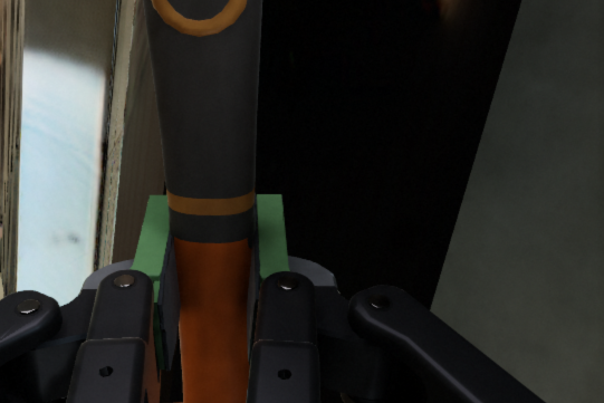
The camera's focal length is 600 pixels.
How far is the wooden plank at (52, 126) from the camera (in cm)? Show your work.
Real size ~ 8.9 cm
Endpoints: (20, 126), (106, 128)
Size in the image = sqrt((106 - 20)**2 + (128 - 126)**2) = 86 px
Distance = focal length * real size / size in the image = 600 * 8.9 / 86 = 62.1 cm
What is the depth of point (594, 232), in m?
0.336
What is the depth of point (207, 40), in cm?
11.8
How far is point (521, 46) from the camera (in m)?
0.380
